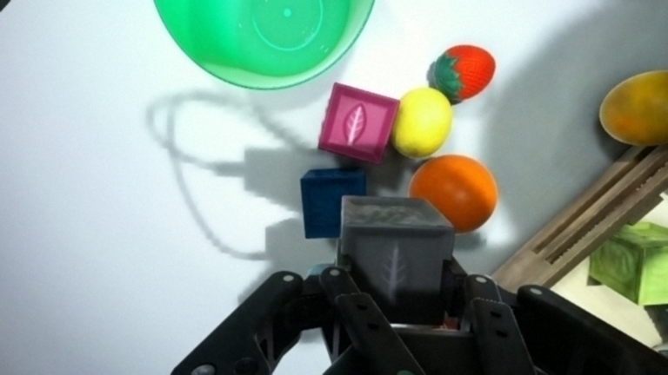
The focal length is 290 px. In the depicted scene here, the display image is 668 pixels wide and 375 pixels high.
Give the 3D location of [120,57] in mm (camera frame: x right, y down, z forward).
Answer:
(-207, -126, 285)

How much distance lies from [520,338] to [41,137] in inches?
16.94

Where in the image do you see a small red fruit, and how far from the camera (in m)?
[465,78], 0.236 m

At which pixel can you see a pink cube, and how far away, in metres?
(366, 121), 0.237 metres

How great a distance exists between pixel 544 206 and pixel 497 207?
4.5cm

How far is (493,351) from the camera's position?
3.03 inches

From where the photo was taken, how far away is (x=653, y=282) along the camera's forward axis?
24.9 centimetres

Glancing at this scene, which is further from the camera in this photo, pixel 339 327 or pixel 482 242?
pixel 482 242

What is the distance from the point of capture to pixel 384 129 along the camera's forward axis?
23.7 centimetres

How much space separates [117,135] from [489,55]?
0.36 metres

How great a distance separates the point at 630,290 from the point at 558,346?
0.24 metres

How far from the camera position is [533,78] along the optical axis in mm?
271

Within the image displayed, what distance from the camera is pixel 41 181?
1.035 feet

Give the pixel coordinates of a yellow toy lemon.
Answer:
[419,137]

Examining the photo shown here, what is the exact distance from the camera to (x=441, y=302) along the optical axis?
14.5 centimetres

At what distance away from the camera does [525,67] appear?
0.883ft

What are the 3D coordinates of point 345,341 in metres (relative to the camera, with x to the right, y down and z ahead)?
(0.004, 0.051, 0.098)

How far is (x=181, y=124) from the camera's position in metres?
0.29

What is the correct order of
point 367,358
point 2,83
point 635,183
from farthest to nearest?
point 2,83
point 635,183
point 367,358
